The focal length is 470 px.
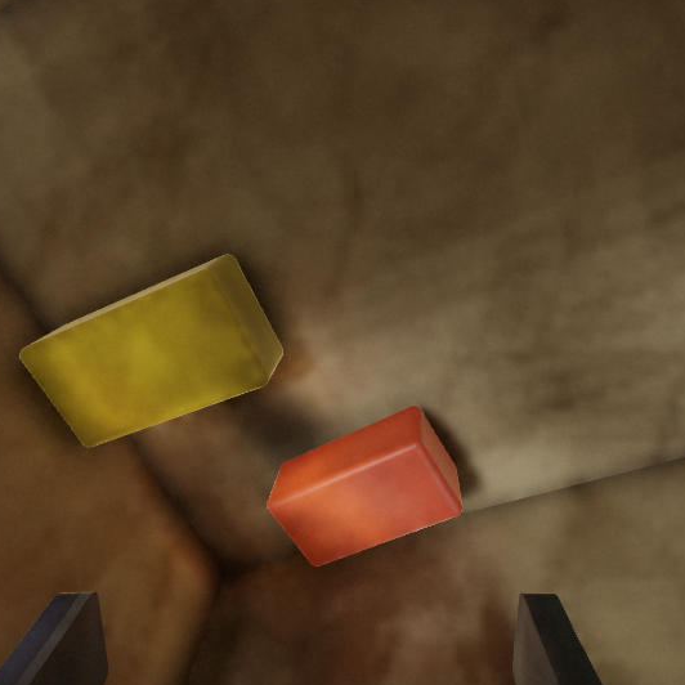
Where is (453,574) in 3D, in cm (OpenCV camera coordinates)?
(3.5, 7.2, 14.8)

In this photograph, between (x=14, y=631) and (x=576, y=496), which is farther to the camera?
(x=576, y=496)

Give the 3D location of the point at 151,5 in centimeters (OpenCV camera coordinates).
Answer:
(-4.7, -8.4, 11.5)

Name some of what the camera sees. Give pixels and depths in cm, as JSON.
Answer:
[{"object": "yellow block", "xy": [157, 374], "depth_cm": 13.2}, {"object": "red block", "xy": [395, 483], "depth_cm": 13.8}]

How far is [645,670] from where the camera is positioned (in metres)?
0.107

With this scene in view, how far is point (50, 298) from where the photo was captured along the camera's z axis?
0.500 ft

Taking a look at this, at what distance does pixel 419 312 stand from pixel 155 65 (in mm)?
97

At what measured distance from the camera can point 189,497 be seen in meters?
0.180

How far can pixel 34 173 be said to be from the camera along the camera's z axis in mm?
136

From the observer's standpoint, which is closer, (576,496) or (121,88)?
(121,88)

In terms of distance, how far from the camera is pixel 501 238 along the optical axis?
127 mm

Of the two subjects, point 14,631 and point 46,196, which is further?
point 46,196

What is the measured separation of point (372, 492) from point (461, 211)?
0.277 feet

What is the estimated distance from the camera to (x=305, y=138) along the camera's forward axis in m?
0.123

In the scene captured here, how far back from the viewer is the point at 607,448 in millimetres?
150

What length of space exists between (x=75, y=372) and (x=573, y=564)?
0.496 ft

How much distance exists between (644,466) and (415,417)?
78 millimetres

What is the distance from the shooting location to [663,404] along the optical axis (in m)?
0.141
